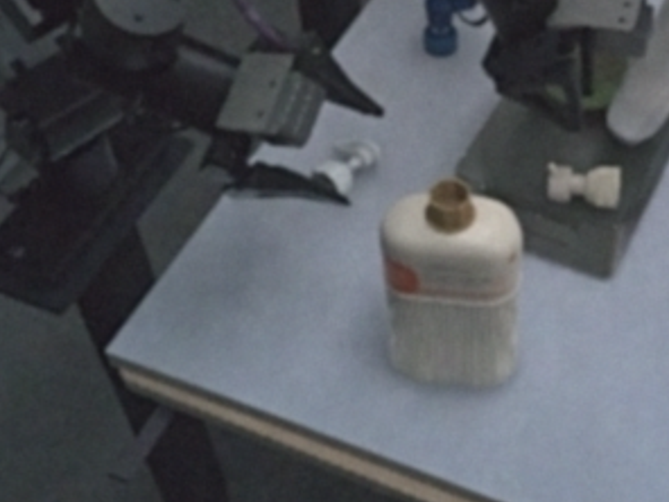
Depth reading at the cream ribbed bottle @ (x=439, y=245) in cm? Just the number.
75.5
Depth reading at the point at (x=231, y=371) in cm? Just the number.
91.6
Depth reading at the point at (x=462, y=64) in cm? Just the number.
112.2
Depth reading at the point at (x=428, y=362) in cm? Just the number.
86.6
Depth reading at the point at (x=21, y=197) in cm? Just the number.
99.1
Depth reading at the point at (x=328, y=116) in cm? Just the number.
109.1
Taking depth into account, what's the distance between the cream ribbed bottle @ (x=439, y=245) and the point at (x=462, y=64) in cm? Just the number.
41.6
